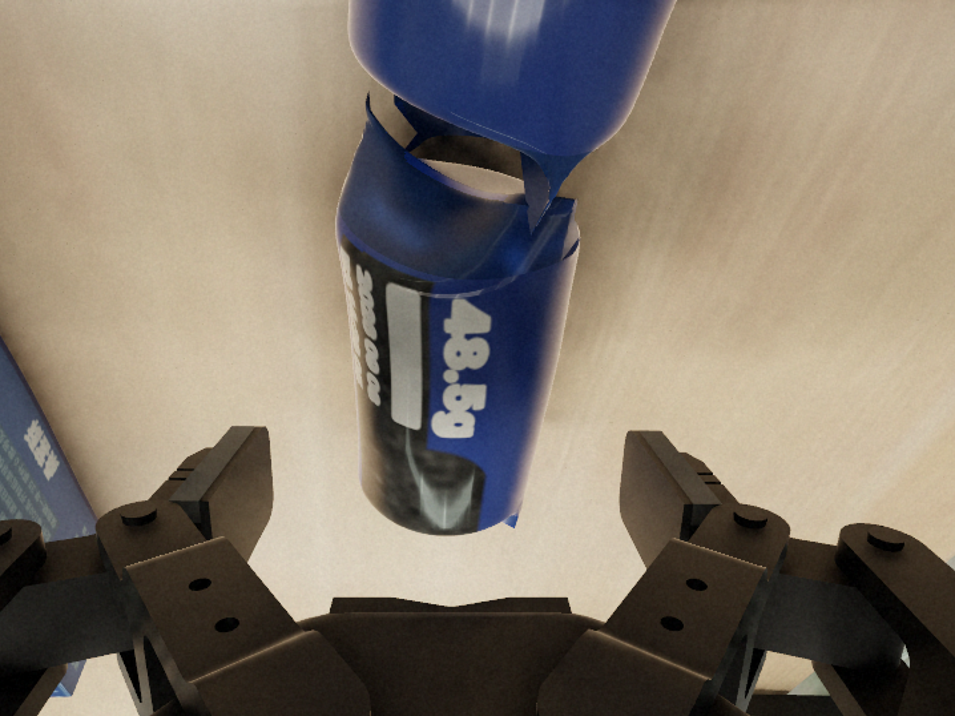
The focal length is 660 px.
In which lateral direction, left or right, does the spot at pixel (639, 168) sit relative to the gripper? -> right
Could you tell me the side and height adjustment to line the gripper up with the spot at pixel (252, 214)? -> left 44 mm and up 54 mm
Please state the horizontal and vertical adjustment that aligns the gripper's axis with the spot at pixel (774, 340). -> right 89 mm and up 20 mm
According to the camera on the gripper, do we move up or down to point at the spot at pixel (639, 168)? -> up
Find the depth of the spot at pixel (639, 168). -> 143 mm
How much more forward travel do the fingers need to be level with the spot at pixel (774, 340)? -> 32 mm
